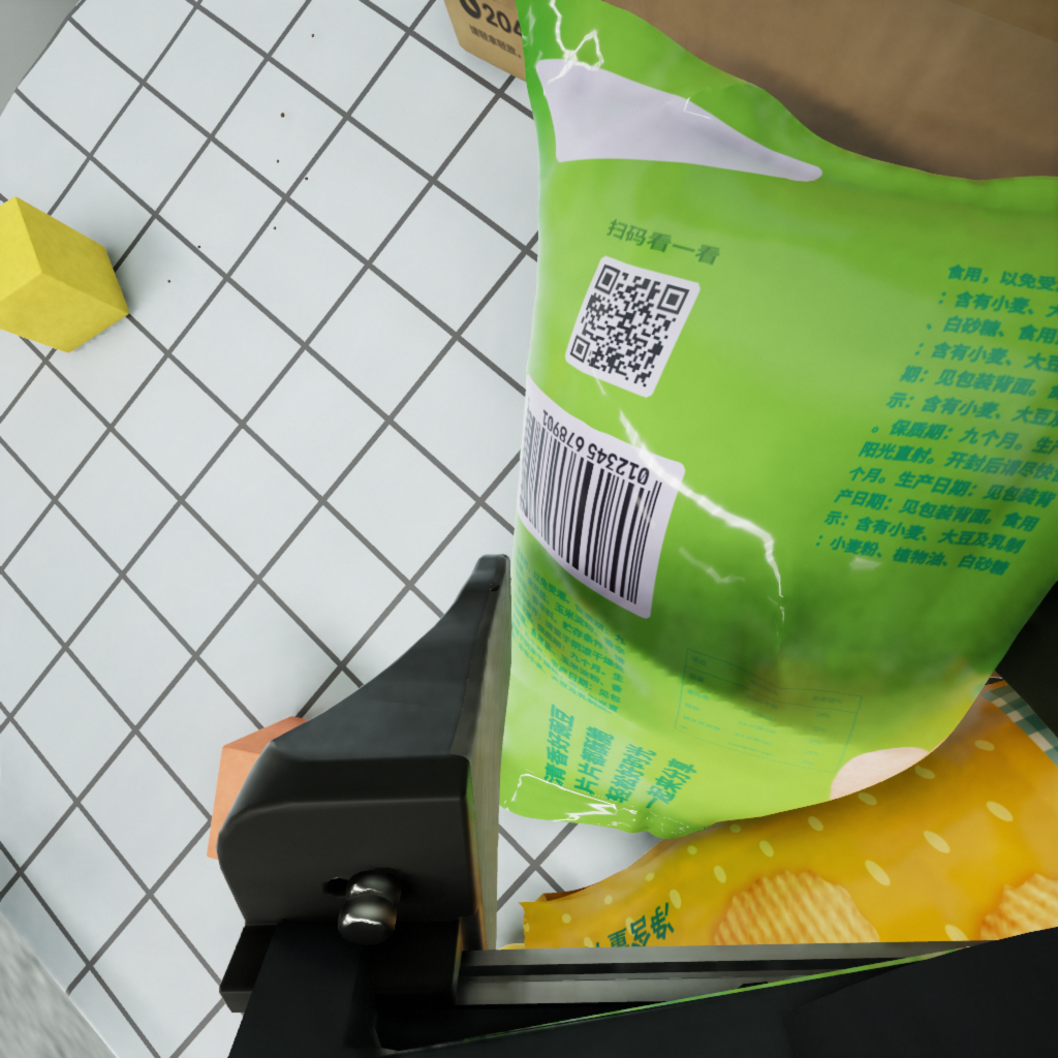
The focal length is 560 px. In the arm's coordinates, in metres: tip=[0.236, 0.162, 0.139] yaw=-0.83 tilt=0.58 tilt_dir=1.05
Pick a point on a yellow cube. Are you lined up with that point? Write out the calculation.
Yellow cube: at (62, 293)
Spot straight below the gripper: (714, 576)
Offset right in the picture ≈ -0.232 m
Offset up in the picture ≈ 0.109 m
Picture right, in the arm's axes = (cos(yaw), sin(yaw)) = (cos(-0.83), sin(-0.83)) = (0.675, -0.738)
Picture up, in the arm's axes = (-sin(yaw), cos(yaw)) = (0.738, 0.675)
Move = offset right × picture right + offset up × picture up = -0.232 × (0.675, -0.738) + 0.109 × (0.738, 0.675) = (-0.076, 0.245) m
New position = tip + move = (0.236, 0.162) + (-0.076, 0.245) = (0.160, 0.407) m
Length of the move = √((-0.076)² + 0.245²) = 0.257 m
Lined up (within 0.02 m)? 0.257 ≥ 0.02, so no
